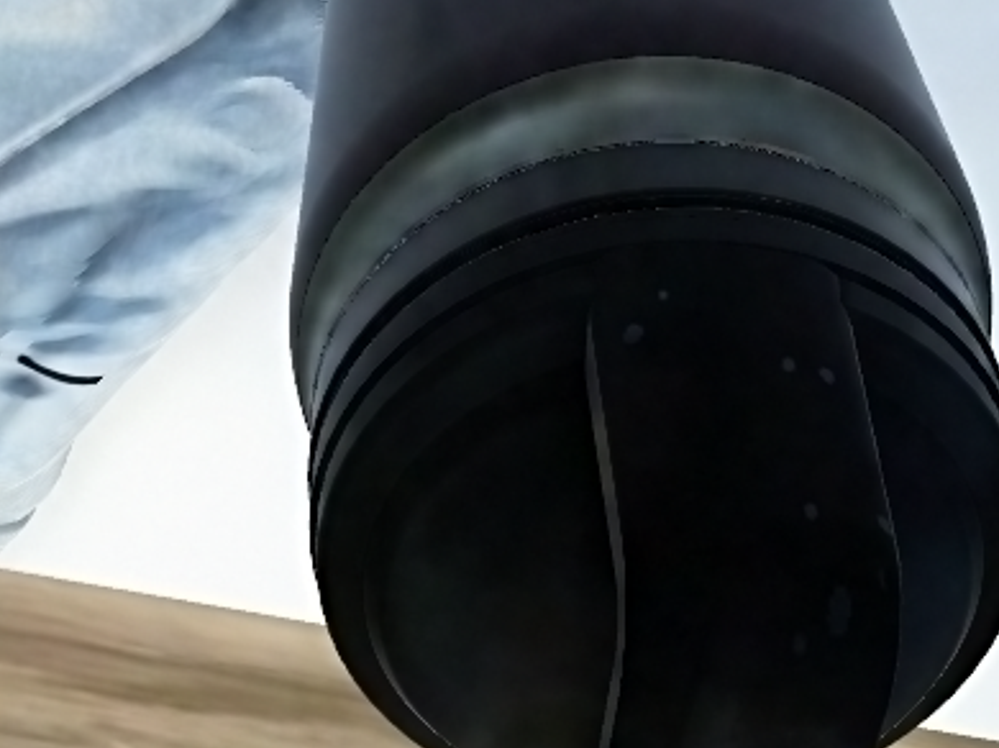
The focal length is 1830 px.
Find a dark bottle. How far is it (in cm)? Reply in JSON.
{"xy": [457, 47], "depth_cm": 20.9}
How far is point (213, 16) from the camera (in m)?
0.424
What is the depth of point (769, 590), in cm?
14.3
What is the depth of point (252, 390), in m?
0.563
